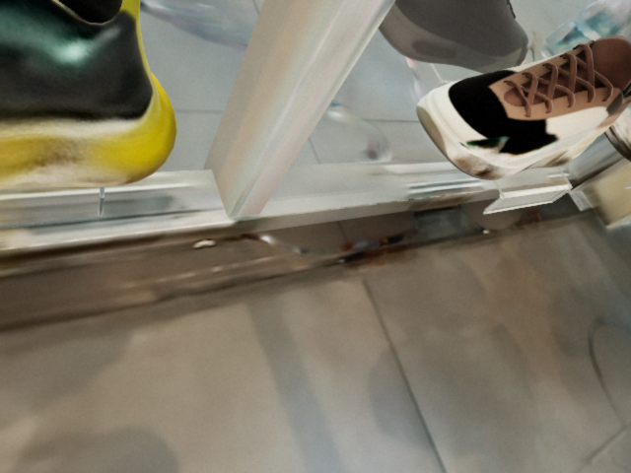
The spot at pixel (584, 59) and the shoe located at (511, 138): distance? (in cm) Answer: About 10.6 cm apart.
Quick one: depth of the spot at pixel (63, 143)? (in cm) Answer: Roughly 18.4 cm.
What's the distance from my viewpoint to the shoe located at (511, 138)? (in cm) Answer: Close to 33.9 cm.
What distance is the spot at pixel (41, 165) from the camera at? (in cm) Answer: 18.7 cm.
